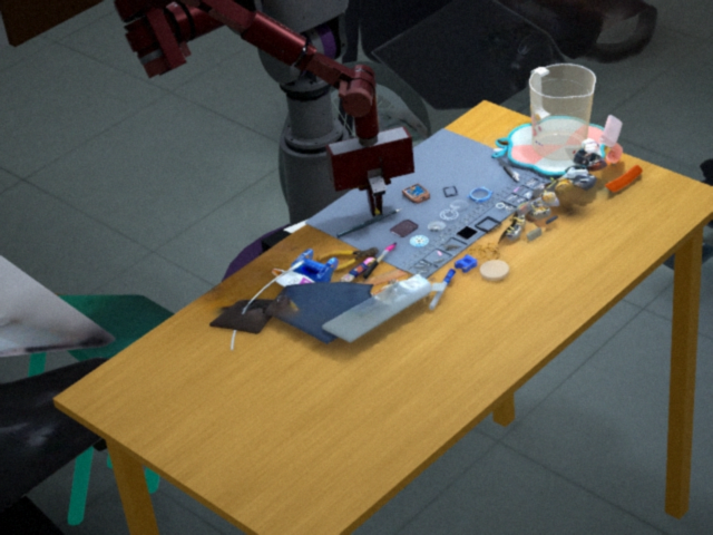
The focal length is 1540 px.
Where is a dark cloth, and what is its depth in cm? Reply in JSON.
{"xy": [325, 304], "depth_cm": 279.4}
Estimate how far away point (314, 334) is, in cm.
273.8
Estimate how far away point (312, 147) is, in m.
3.49
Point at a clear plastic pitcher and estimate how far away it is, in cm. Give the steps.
Location: (564, 88)
Endpoints: (562, 63), (562, 160)
Apparent size = 160 - 63 = 97 px
Actual size ~ 19.6 cm
Depth = focal length * actual size / apparent size = 1540 * 19.6 / 97 = 311.2 cm
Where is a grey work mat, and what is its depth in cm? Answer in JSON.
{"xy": [440, 168], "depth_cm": 315.4}
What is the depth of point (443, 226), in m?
2.99
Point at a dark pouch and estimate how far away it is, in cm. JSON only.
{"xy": [255, 324], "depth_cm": 279.9}
